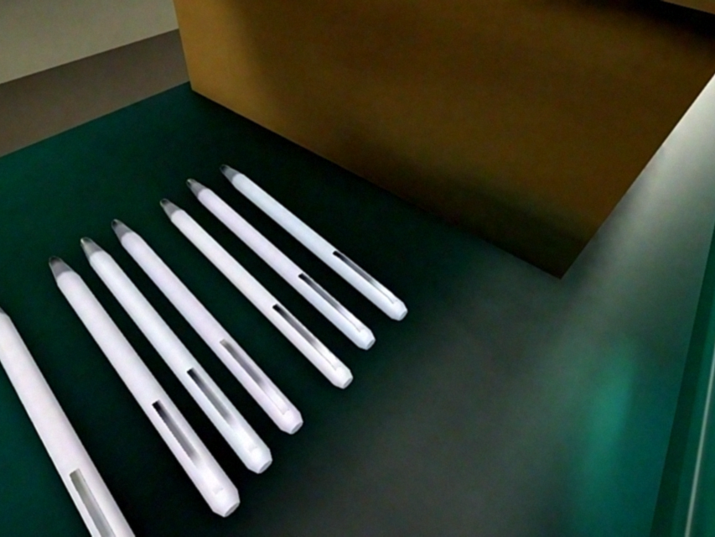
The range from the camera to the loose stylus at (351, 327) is 0.151m.
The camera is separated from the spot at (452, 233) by 0.199m.
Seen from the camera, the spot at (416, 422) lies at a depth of 0.138m.
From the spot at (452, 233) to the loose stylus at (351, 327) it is 0.078m.
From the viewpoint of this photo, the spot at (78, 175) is 0.201m away.
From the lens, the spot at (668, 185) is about 0.243m away.
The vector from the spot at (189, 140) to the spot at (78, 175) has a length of 0.058m.
